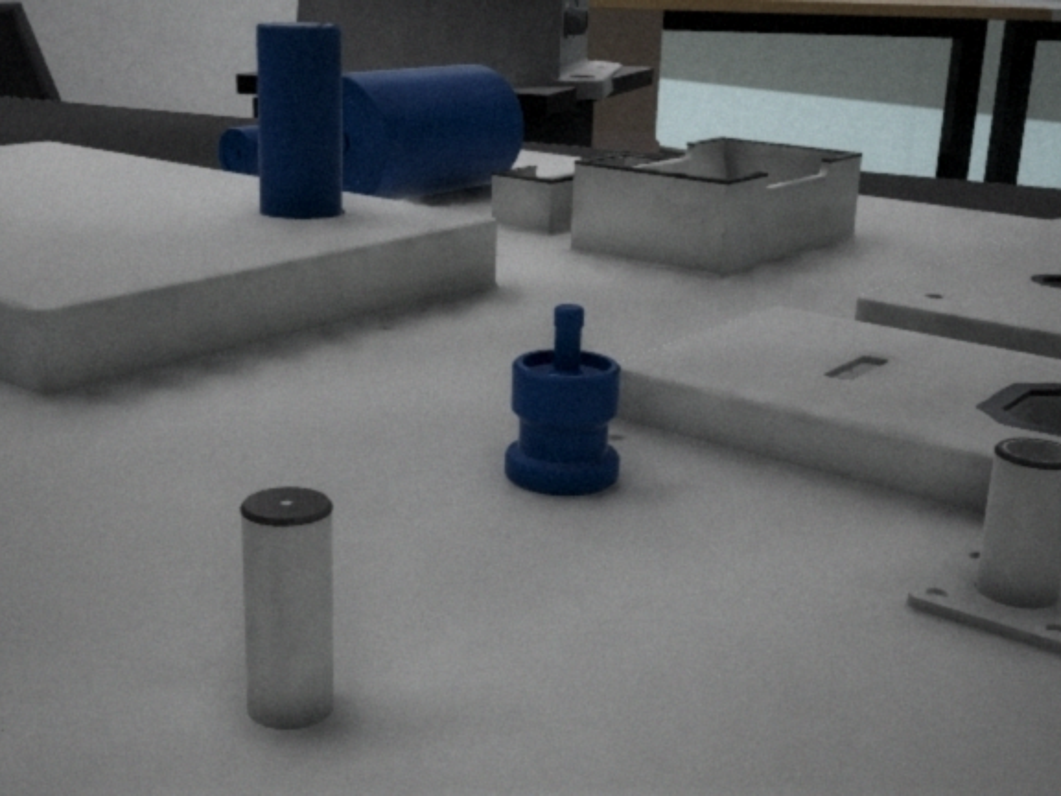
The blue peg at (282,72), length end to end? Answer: Approximately 3.7 centimeters
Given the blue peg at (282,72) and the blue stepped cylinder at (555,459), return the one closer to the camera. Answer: The blue stepped cylinder
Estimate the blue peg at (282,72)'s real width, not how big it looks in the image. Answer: Approximately 1.6 centimeters
